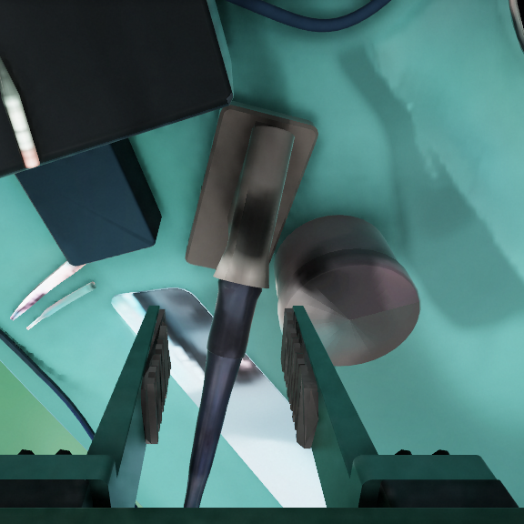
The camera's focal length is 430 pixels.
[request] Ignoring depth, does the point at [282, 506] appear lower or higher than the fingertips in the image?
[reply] lower
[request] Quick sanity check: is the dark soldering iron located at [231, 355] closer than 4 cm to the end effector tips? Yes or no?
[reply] no
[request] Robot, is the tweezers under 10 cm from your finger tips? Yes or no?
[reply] no
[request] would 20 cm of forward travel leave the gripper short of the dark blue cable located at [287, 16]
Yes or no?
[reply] no
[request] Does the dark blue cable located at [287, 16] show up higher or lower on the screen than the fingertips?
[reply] higher
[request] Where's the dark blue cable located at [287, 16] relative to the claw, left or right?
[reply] right
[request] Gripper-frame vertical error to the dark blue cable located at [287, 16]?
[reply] 11.9 cm up
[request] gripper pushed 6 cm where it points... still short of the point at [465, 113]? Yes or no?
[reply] yes
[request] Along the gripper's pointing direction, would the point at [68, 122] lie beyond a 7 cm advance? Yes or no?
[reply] no
